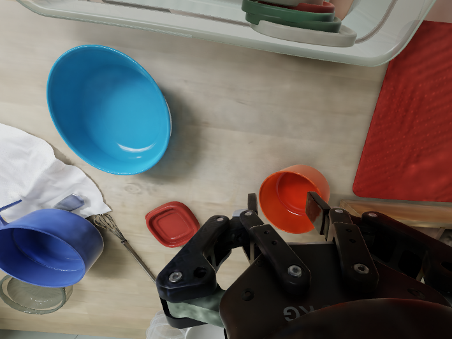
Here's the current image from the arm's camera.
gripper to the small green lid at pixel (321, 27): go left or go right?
right
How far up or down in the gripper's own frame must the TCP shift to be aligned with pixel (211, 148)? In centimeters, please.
up by 3.5 centimeters
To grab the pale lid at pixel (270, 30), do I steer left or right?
left
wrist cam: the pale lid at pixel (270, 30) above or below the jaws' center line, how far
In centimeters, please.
up by 14.4 centimeters
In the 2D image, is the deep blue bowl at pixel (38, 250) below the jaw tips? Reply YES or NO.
YES
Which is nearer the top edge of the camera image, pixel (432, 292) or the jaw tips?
the jaw tips
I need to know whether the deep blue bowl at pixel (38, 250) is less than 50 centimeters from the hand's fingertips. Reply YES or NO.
YES
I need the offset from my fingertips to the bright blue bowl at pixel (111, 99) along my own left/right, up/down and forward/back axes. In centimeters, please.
left by 18.3 centimeters, up by 9.0 centimeters, forward by 7.5 centimeters
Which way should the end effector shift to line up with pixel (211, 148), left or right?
left
